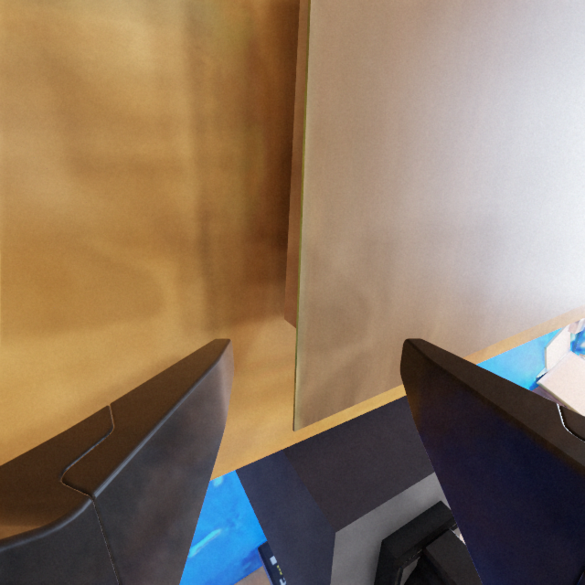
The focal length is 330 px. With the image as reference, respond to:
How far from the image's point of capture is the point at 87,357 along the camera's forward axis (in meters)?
0.087

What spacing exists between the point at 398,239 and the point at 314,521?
0.200 metres

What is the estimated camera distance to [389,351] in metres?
0.099

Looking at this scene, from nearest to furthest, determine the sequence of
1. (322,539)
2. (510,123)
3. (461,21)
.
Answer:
(461,21)
(510,123)
(322,539)

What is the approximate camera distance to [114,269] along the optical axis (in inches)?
3.29

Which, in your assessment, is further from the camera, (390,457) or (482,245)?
(390,457)

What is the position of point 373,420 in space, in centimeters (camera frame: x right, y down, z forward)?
(6.5, 10.4, 26.6)

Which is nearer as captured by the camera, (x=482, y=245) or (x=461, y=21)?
(x=461, y=21)

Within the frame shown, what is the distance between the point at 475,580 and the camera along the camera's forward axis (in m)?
0.193

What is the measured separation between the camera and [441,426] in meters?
0.065

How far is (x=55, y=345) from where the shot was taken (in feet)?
0.271

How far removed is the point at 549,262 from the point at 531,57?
0.083 meters

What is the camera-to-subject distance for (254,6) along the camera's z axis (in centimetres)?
7.9

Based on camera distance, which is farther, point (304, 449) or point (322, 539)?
point (304, 449)

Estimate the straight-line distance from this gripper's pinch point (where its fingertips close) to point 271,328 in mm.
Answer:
31

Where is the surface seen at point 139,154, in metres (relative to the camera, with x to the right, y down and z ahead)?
(-0.036, -0.033, 0.078)

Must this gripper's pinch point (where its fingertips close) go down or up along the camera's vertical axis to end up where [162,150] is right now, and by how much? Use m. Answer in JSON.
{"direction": "up", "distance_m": 0.051}

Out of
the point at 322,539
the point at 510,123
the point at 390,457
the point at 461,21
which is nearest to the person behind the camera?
the point at 461,21

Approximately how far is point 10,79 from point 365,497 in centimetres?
24.1

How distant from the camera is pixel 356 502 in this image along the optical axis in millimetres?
202

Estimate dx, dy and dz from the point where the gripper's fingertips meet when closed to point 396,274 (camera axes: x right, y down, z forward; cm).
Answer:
(2.1, -2.2, 0.3)

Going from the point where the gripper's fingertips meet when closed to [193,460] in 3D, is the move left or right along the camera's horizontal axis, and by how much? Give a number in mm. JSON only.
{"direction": "left", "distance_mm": 24}

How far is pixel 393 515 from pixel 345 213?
0.728 feet

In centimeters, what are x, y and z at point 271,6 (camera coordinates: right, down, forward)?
(-0.5, -7.0, 8.1)

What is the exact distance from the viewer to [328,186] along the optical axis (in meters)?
0.068

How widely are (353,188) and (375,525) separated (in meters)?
0.218

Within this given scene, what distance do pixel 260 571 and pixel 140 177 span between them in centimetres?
150.9
